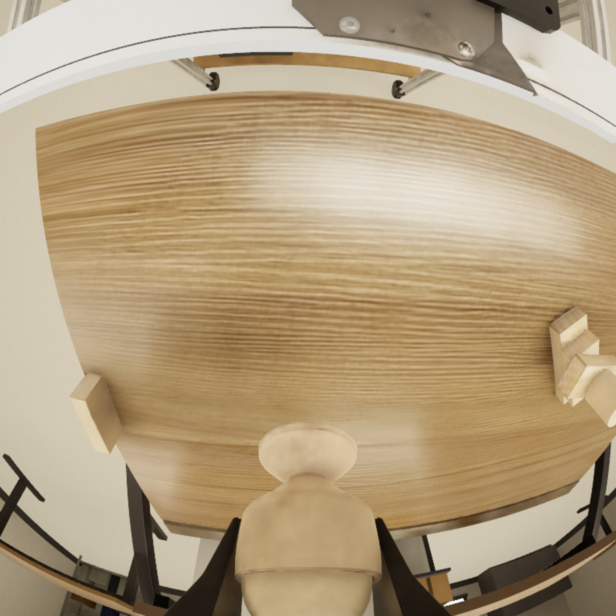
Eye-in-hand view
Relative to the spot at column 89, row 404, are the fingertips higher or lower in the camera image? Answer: lower
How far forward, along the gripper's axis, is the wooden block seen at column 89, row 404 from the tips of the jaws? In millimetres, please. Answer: 83
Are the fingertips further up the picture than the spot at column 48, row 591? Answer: yes
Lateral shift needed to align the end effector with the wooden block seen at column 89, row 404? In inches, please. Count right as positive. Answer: -6.0
